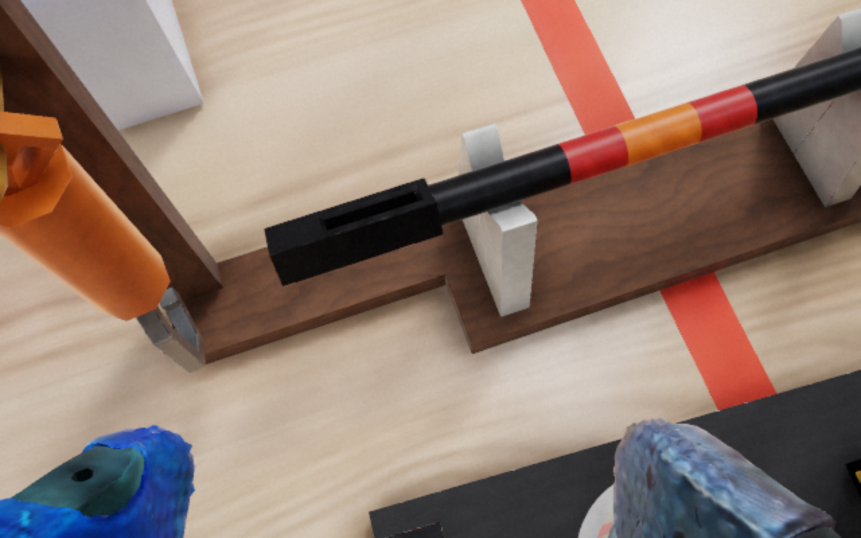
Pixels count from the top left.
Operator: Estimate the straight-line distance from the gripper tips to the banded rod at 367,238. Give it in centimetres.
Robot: roughly 10.8 centimeters
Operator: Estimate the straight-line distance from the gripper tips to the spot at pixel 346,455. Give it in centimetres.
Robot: roughly 15.2 centimeters
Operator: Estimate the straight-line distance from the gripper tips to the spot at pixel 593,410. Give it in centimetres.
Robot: roughly 16.0 centimeters
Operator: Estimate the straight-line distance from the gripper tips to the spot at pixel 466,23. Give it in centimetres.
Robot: roughly 23.7 centimeters
